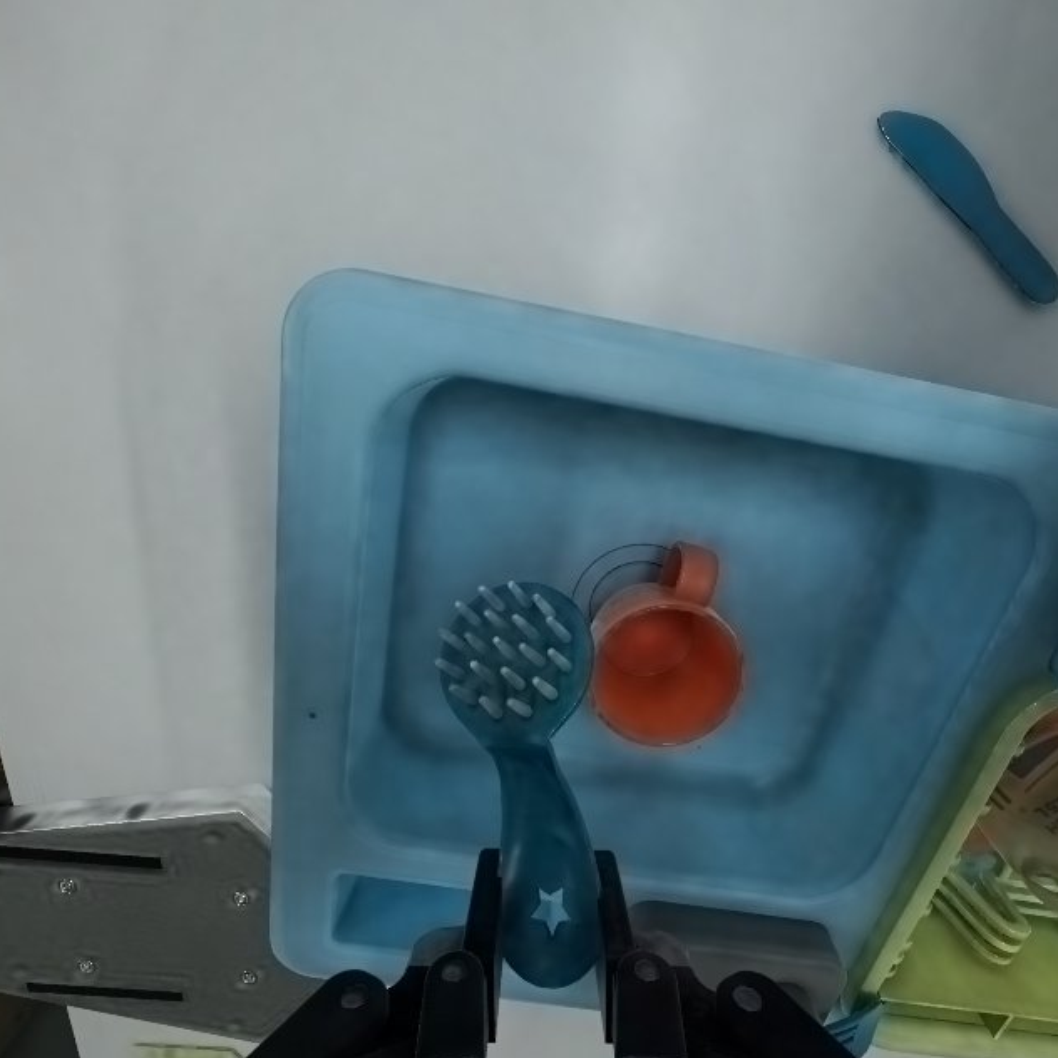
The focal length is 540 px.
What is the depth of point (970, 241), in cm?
22.2
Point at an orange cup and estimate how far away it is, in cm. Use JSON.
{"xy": [690, 675], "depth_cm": 22.7}
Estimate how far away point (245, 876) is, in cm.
30.5
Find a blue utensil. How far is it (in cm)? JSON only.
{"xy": [504, 648], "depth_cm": 12.3}
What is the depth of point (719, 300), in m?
0.23
